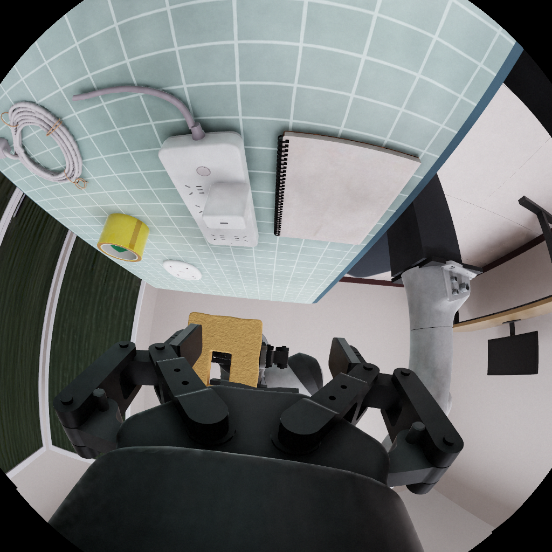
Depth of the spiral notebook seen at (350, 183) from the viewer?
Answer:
around 244 millimetres
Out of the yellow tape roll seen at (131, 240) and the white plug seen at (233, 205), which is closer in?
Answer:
the white plug
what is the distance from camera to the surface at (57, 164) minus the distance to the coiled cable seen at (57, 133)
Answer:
around 58 millimetres
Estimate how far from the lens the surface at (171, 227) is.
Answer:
around 403 millimetres
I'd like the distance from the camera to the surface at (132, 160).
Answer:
around 230 millimetres
